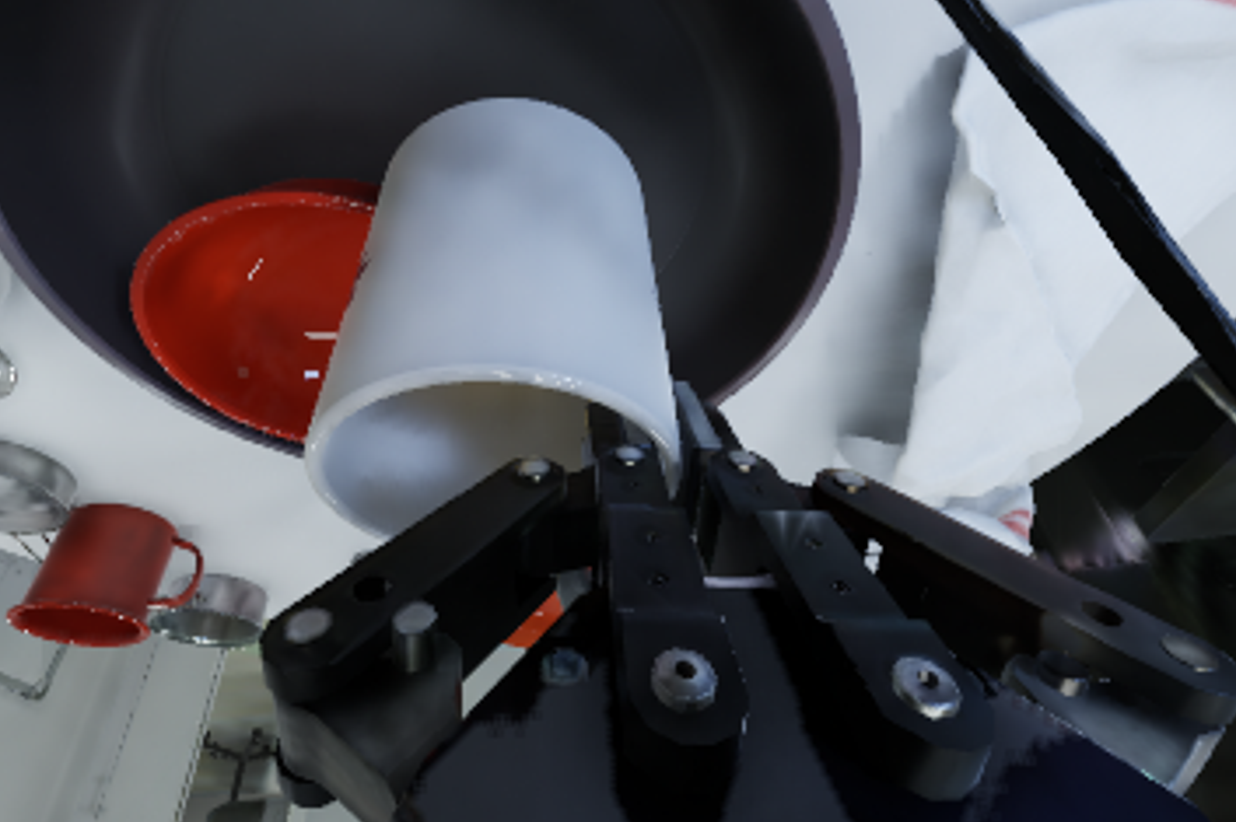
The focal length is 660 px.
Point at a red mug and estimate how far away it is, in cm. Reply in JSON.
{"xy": [124, 575], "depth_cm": 47.4}
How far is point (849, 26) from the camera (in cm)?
24.5
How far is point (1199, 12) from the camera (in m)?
0.221
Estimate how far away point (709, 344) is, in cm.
32.6
